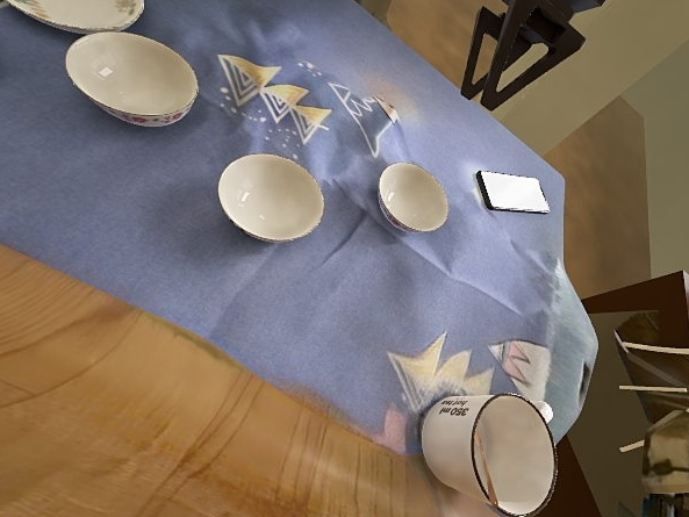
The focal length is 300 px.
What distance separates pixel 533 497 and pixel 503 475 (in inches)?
1.58

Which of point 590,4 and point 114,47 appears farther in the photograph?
point 114,47

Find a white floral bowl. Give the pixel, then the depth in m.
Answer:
(281,203), 0.321 m

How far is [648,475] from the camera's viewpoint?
0.919 feet

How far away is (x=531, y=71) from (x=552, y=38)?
23mm

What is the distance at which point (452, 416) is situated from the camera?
236 millimetres

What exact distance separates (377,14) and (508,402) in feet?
3.741

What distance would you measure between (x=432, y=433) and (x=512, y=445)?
81 mm

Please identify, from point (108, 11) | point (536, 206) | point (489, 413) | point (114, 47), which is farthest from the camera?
point (536, 206)

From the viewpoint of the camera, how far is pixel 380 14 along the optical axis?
101.2 centimetres

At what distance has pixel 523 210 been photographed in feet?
1.460

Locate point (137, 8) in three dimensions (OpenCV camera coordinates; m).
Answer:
(-0.204, -0.247, 0.356)

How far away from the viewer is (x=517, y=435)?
246mm

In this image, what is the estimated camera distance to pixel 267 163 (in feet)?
1.008

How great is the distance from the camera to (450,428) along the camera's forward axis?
23.0 cm

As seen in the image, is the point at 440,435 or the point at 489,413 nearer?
the point at 440,435

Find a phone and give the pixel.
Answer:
[504, 189]

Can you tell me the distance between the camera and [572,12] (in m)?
0.225

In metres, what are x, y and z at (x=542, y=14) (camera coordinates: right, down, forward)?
(0.156, -0.188, 0.236)
